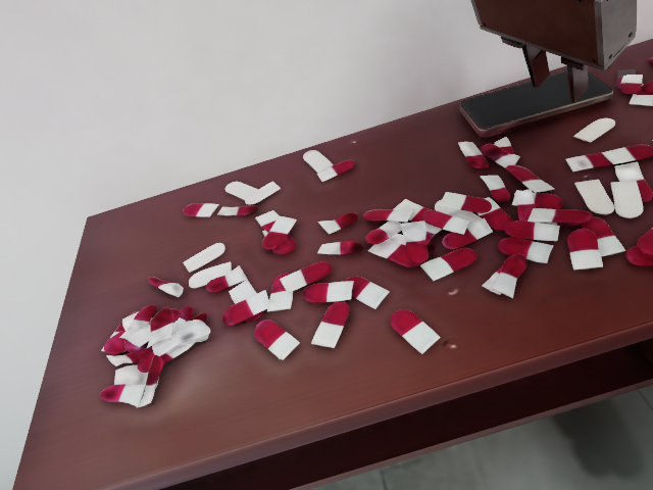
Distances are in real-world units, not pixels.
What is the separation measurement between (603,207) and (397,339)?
24.5 cm

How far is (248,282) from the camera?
1.698 feet

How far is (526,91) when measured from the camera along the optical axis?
2.073 feet

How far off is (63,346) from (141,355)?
11.4cm

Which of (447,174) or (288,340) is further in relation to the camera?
(447,174)

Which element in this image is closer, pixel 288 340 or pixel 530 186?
pixel 288 340

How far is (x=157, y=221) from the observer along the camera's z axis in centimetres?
64.0

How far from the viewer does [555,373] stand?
511 mm

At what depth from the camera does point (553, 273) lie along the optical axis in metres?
0.442

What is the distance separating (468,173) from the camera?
0.565 meters

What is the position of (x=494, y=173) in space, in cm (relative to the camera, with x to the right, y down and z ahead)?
(19.1, -8.2, 55.5)

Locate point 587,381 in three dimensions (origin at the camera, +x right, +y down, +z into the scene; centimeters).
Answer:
(26.6, 13.9, 49.8)

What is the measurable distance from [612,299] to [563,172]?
0.175 metres

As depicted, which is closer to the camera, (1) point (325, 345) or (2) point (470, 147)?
(1) point (325, 345)

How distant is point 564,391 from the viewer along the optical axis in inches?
19.53

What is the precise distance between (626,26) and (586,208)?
16.7cm

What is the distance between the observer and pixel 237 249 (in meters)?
0.564

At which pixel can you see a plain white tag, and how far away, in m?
(594, 202), 0.485 m
